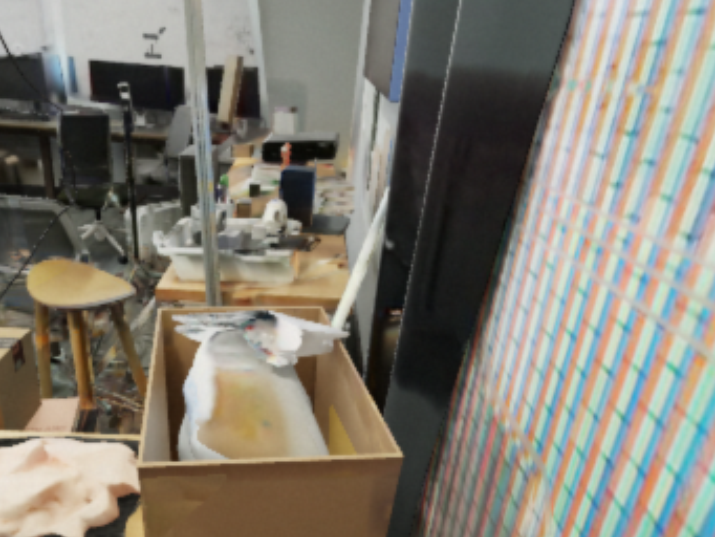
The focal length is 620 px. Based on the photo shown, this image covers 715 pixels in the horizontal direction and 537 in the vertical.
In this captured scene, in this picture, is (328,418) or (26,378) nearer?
(328,418)

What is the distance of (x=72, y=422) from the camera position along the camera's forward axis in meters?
1.670

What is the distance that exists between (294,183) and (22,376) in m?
0.954

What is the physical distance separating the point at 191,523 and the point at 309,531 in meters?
0.127

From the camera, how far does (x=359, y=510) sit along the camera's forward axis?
2.116 feet

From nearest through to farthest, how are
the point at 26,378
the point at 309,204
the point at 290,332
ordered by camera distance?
the point at 290,332, the point at 26,378, the point at 309,204

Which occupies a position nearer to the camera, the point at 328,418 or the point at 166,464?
the point at 166,464

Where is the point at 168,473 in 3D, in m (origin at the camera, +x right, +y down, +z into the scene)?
(-0.192, 0.203, 0.578)

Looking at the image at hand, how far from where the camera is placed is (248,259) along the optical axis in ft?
5.439

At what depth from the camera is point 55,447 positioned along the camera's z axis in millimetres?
966

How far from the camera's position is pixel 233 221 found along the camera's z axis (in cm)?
188.4

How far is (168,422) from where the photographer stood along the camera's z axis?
0.986 meters

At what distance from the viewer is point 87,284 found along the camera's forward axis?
206.1 centimetres

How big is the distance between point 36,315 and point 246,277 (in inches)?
33.89

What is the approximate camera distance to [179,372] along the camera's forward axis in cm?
96.1

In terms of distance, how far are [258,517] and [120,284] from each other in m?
1.638

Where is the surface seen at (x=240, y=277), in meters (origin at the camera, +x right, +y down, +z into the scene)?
(-0.339, 0.034, 1.694)
